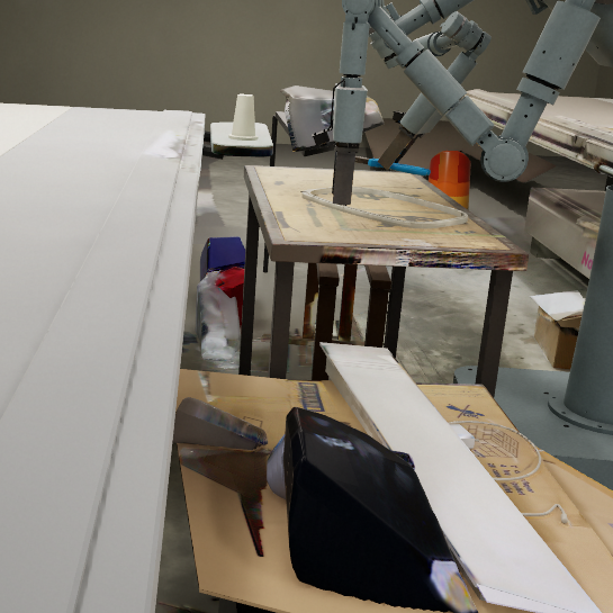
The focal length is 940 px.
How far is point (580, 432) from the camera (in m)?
2.01
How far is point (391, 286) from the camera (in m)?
2.46
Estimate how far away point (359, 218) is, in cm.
182.4
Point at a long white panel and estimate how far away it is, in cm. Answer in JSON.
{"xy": [440, 460], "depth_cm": 131.1}
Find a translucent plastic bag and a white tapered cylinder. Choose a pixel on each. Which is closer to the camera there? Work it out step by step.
Translucent plastic bag: pixel (219, 307), depth ≈ 344.2 cm
White tapered cylinder: pixel (246, 107), depth ≈ 259.5 cm
Comparison: 259.5 < 344.2
Answer: white tapered cylinder
